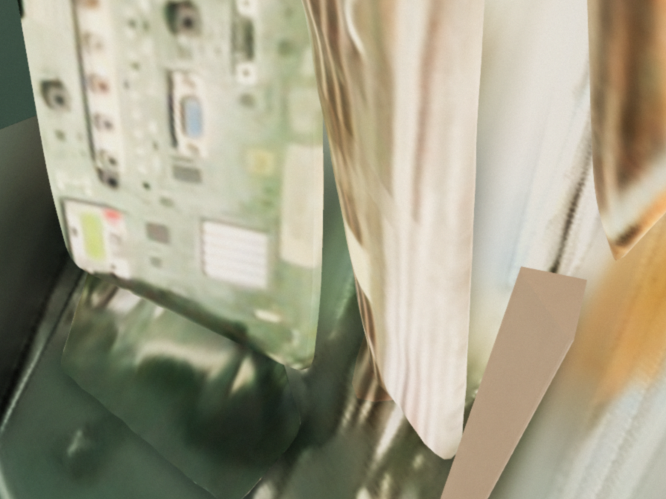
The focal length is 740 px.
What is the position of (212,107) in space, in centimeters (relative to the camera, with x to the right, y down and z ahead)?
(-4.2, -5.0, 25.6)

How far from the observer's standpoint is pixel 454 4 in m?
0.124

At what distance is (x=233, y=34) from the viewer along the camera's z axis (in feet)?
0.784

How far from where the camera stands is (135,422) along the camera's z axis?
0.300 metres

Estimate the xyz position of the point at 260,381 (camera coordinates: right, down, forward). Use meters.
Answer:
(-0.030, 0.055, 0.307)

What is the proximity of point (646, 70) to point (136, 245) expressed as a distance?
24.1 cm

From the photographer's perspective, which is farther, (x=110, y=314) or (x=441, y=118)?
(x=110, y=314)

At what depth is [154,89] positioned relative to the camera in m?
0.259

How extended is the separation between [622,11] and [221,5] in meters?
0.166

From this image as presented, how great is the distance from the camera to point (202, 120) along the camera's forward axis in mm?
260

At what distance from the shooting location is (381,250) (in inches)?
8.27

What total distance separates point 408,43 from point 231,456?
0.205 meters

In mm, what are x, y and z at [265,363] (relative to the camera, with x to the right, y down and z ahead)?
(-29, 48, 313)

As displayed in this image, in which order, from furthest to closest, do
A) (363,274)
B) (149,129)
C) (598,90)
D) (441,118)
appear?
(149,129)
(363,274)
(441,118)
(598,90)

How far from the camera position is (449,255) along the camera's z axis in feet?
0.581

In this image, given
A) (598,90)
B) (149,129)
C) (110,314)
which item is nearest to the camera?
(598,90)

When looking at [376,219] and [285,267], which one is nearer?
[376,219]

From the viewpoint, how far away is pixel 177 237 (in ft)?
0.966

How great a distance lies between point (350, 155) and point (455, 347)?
6.2cm

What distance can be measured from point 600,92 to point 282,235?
17.7cm

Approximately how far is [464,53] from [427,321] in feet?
0.306

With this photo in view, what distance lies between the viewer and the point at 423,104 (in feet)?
0.470

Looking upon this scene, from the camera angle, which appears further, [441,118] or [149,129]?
[149,129]
